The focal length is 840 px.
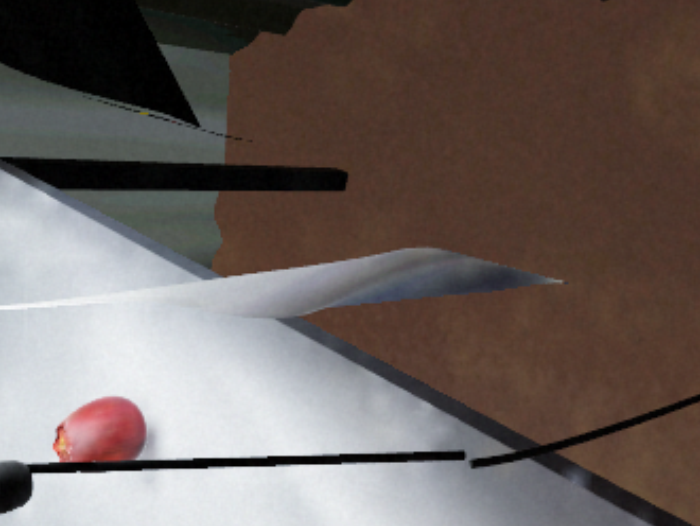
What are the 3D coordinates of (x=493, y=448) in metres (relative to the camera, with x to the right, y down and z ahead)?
(0.094, 0.122, 0.537)

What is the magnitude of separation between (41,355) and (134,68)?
1.792ft

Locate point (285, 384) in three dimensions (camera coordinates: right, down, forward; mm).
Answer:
(-53, 101, 691)

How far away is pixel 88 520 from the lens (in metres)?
0.967

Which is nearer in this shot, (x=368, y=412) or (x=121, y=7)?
(x=121, y=7)

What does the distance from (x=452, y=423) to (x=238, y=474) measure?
0.863 feet

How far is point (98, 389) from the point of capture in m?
0.926

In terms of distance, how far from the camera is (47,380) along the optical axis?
1.017m

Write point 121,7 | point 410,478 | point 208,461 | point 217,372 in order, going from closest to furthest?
1. point 208,461
2. point 121,7
3. point 410,478
4. point 217,372

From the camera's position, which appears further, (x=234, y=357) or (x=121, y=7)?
(x=234, y=357)

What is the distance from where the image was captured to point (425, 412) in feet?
1.900

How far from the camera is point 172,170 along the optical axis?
1.431m

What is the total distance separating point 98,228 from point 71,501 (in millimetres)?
335

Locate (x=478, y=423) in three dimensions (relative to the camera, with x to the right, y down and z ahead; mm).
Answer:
(87, 109, 557)

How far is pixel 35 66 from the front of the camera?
0.718 metres

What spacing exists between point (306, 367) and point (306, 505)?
0.377 feet

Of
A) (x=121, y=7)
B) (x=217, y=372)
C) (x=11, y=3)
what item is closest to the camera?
(x=121, y=7)

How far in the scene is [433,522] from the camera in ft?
1.901

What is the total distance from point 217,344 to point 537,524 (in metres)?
0.351

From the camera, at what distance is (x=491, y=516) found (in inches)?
21.33

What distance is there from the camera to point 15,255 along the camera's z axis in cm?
105.7

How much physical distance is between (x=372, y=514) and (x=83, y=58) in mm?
401

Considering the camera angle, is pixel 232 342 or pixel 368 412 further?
pixel 232 342
